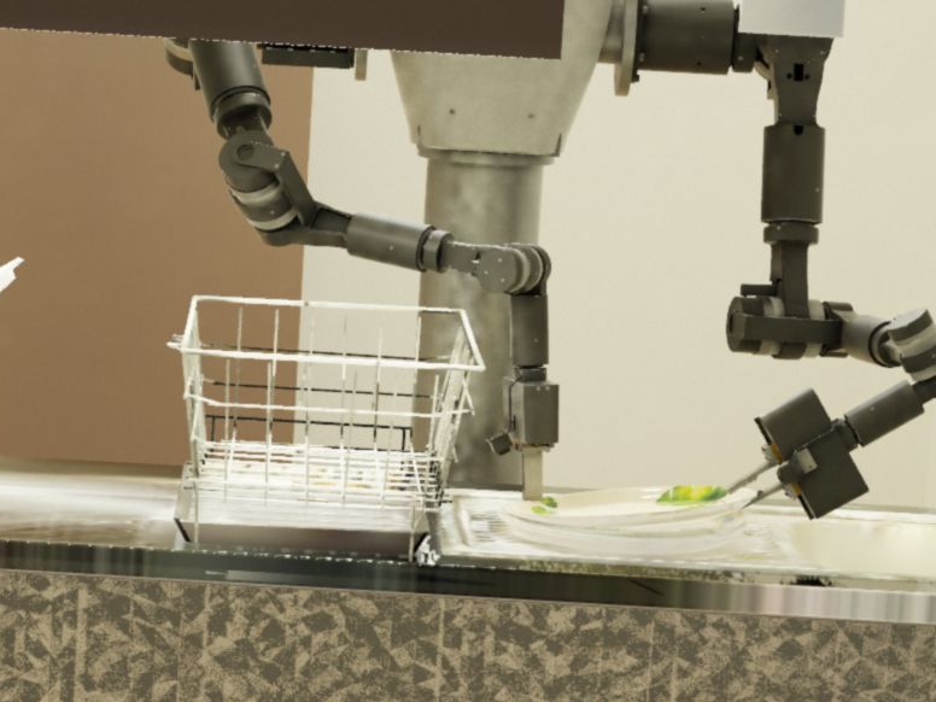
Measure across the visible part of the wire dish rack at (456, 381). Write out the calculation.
Actual span ≈ 32.7 cm
Edge pixels: (188, 422), (455, 436)
Span in the image = √((455 − 188)² + (436 − 422)²) = 267 px
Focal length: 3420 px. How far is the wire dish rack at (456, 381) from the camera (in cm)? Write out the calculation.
Distance = focal length × actual span ÷ span in the image = 3420 × 32.7 ÷ 267 = 418.9 cm
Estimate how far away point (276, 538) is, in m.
4.010
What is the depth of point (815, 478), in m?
4.204
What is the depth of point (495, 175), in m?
4.579
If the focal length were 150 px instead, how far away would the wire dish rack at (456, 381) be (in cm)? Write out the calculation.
Distance = focal length × actual span ÷ span in the image = 150 × 32.7 ÷ 267 = 18.4 cm
